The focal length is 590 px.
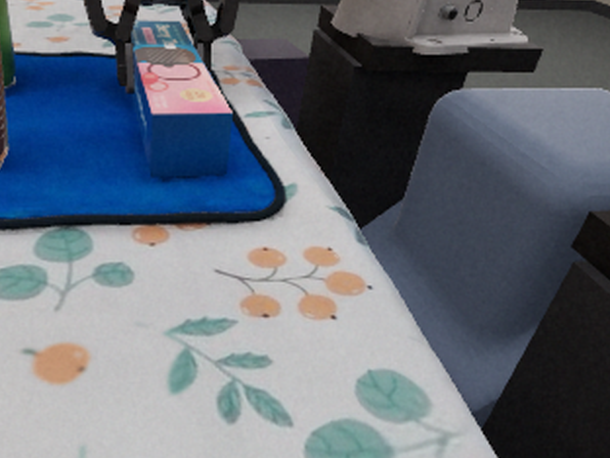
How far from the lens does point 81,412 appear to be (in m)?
0.225

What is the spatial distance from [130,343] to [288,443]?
0.086 metres

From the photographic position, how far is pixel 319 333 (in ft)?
0.952

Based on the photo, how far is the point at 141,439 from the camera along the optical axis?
0.220m

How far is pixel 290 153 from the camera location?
0.455 meters

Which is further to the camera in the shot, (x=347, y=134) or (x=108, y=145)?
(x=347, y=134)

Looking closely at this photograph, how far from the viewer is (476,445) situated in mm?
251

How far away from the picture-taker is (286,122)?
1.660 feet

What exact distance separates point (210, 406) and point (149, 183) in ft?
0.611

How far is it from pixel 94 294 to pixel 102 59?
13.87 inches

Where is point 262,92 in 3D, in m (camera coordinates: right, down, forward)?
(-0.041, -0.126, 0.553)

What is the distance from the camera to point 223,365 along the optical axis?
26.1cm

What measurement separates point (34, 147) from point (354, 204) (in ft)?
1.513

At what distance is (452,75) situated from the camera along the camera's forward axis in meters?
0.720

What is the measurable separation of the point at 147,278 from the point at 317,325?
0.093 m

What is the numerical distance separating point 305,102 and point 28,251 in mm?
563

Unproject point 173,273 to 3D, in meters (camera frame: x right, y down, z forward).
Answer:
(-0.072, 0.024, 0.311)

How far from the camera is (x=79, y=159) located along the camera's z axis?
1.291ft

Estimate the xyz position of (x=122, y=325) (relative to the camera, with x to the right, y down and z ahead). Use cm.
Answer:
(-8.8, 4.7, 27.1)
